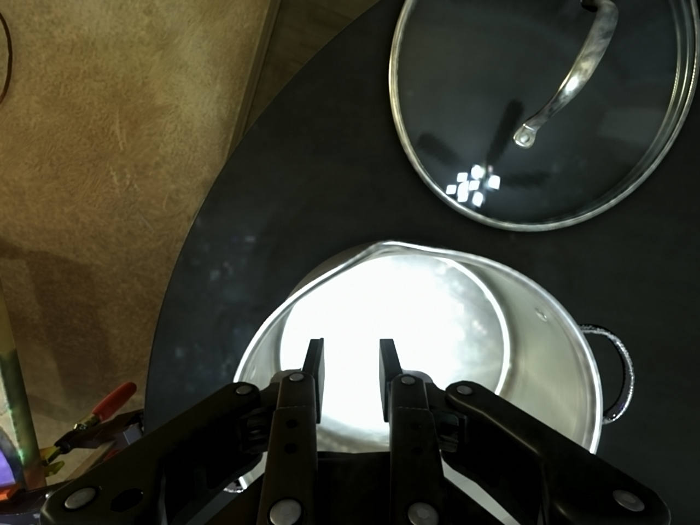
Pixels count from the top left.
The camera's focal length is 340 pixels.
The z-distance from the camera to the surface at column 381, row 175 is 30.7 centimetres.
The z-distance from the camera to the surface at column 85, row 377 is 115.5 centimetres.
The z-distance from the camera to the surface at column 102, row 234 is 105.7 centimetres.
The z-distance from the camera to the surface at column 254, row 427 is 11.4 centimetres.
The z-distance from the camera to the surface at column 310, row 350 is 15.2 centimetres.
